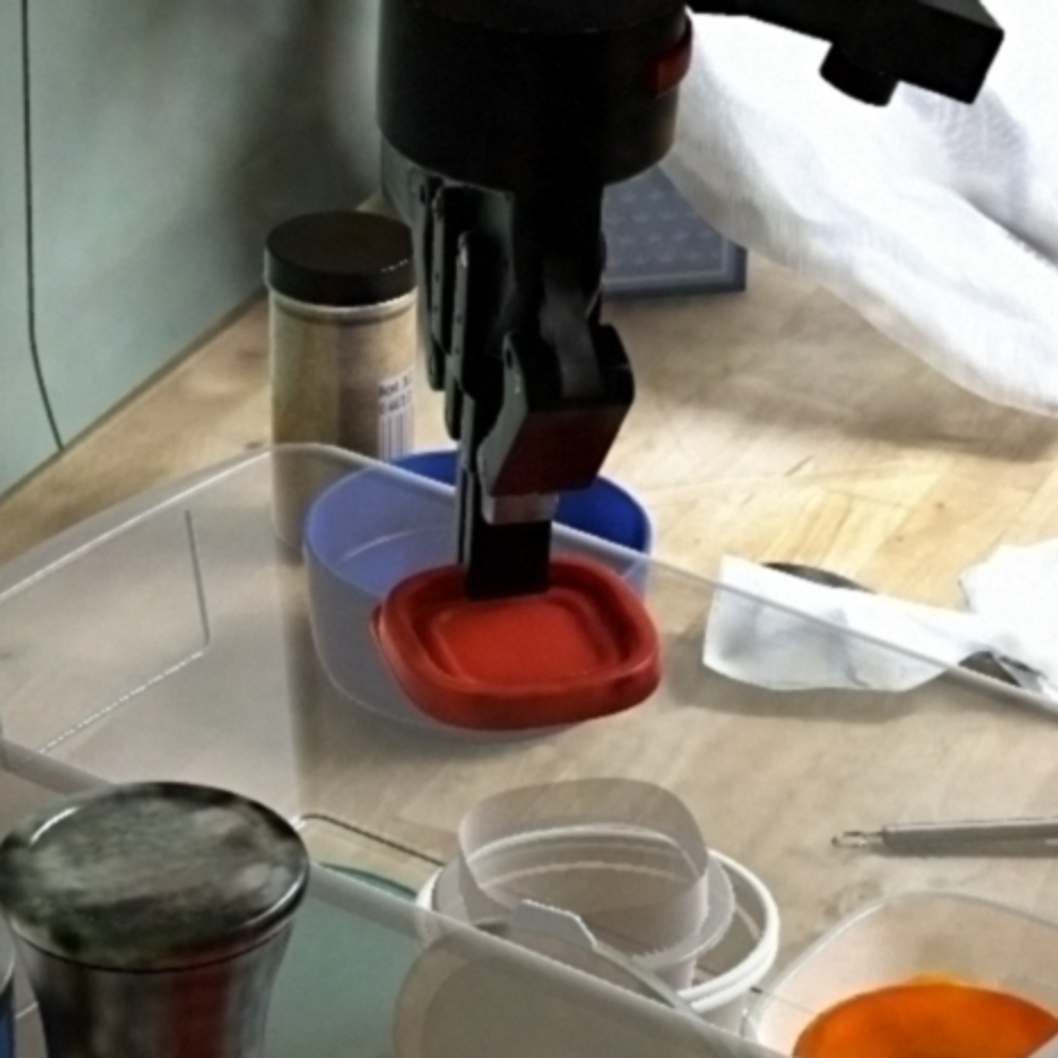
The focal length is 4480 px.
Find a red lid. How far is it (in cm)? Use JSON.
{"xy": [444, 670], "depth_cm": 112.7}
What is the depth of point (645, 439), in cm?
155.2
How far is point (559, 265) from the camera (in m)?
1.080
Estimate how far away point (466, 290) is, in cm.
109.9
